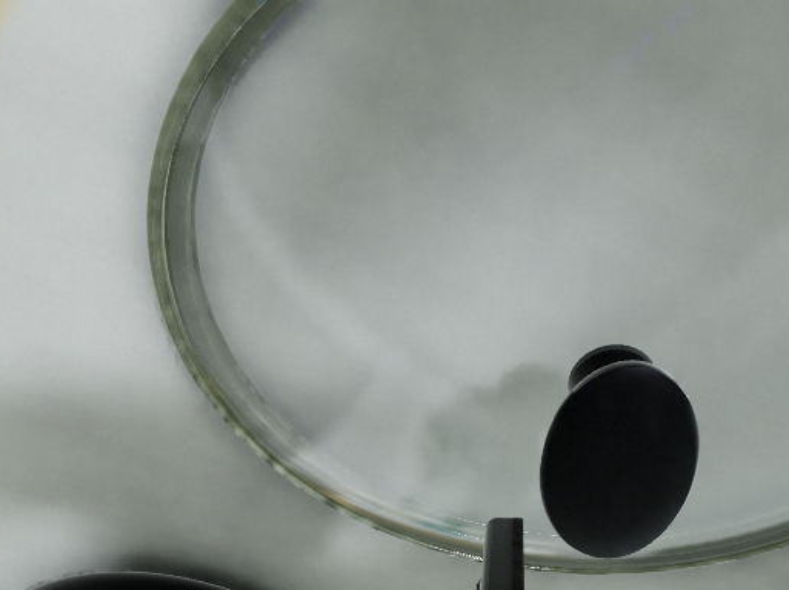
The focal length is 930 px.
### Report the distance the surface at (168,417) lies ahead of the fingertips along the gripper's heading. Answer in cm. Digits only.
11.5

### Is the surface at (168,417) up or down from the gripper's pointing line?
down

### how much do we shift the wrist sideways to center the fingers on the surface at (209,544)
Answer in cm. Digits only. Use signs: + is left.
+13.9

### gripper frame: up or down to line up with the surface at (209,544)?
down

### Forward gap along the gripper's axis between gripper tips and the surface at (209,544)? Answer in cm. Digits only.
15.1

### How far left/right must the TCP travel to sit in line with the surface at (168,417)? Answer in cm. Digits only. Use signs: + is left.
+13.6

